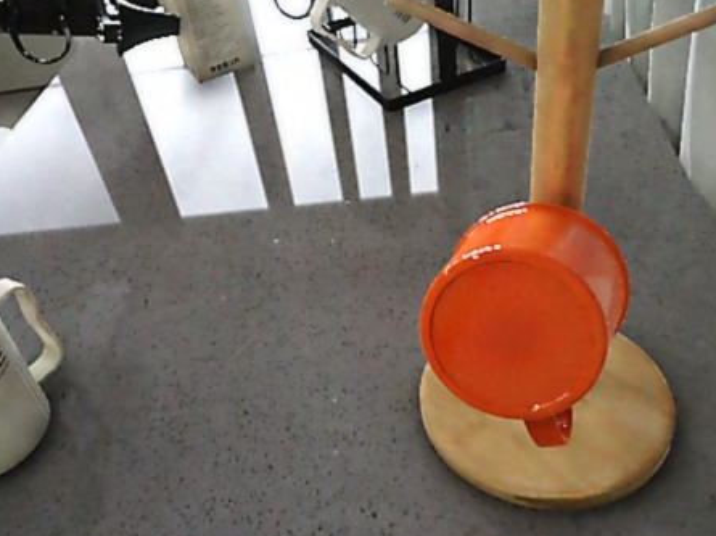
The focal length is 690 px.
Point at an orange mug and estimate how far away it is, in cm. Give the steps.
Location: (541, 287)
Endpoints: (440, 273), (607, 352)
Size in pixels = √((607 − 440)² + (352 − 273)²) = 185 px
Physical size ≈ 6.1 cm
Depth = focal length × physical size ÷ size in pixels = 690 × 6.1 ÷ 185 = 22.8 cm
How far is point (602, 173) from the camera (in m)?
0.54
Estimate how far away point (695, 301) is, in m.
0.42
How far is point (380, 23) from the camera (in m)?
0.62
